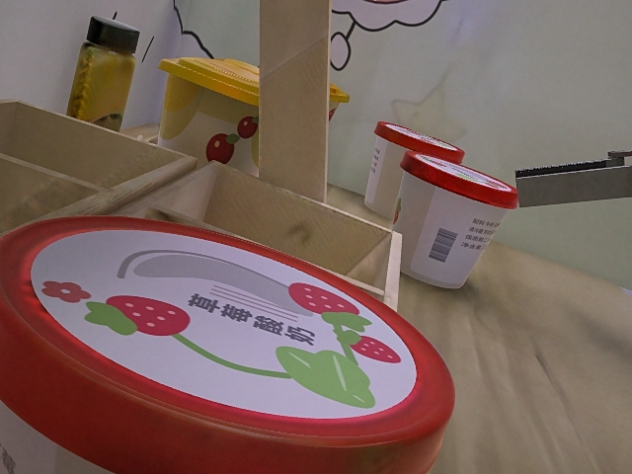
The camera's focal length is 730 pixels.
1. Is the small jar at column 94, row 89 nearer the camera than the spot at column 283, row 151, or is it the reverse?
the spot at column 283, row 151
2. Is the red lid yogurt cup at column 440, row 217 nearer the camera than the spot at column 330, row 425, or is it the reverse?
the spot at column 330, row 425
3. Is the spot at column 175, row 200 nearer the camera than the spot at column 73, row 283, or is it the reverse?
the spot at column 73, row 283
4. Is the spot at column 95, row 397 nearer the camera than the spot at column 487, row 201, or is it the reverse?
the spot at column 95, row 397
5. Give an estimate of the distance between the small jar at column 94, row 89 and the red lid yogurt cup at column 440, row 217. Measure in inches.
roughly 11.6 in
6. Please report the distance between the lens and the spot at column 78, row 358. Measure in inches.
roughly 4.5 in
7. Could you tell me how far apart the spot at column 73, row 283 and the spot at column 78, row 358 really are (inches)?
roughly 1.1 in
